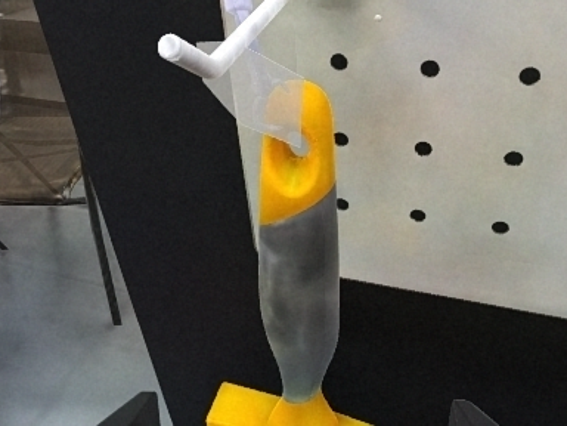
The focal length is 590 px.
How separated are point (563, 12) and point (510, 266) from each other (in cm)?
9.5

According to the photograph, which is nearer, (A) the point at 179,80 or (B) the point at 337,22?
(B) the point at 337,22

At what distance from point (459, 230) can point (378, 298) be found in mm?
103

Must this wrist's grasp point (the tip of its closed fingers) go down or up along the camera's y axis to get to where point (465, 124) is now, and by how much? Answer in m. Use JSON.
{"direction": "up", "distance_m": 0.067}

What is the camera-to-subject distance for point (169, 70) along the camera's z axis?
260 mm

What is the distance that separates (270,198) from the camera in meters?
0.15

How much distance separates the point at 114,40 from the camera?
0.26 meters

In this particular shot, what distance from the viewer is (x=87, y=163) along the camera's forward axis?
30.6 cm

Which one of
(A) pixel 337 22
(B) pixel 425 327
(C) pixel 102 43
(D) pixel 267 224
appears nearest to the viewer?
(D) pixel 267 224

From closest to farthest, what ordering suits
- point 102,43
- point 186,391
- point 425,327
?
point 102,43
point 425,327
point 186,391

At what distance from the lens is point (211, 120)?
0.27 meters

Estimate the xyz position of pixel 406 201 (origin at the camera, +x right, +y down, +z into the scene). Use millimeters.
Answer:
(45, -4, 217)

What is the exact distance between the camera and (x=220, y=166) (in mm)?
286

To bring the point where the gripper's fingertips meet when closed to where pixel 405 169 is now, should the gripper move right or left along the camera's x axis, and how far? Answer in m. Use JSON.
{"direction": "right", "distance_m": 0.039}

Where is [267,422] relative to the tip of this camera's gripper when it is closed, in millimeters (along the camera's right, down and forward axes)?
(-9, 39, 110)

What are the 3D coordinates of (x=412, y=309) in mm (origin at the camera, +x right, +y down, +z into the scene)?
(67, 51, 310)

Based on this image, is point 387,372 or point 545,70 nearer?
point 545,70

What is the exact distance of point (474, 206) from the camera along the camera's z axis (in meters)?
0.21

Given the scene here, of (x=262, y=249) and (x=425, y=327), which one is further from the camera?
(x=425, y=327)

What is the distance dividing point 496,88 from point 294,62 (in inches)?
2.55

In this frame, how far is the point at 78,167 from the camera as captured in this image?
4.706 ft

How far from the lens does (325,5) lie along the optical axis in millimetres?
183

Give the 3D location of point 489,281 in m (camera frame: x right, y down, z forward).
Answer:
(0.079, 0.026, 0.228)

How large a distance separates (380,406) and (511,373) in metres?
0.09

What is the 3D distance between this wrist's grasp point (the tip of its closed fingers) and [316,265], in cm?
5.6

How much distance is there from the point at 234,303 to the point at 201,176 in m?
0.09
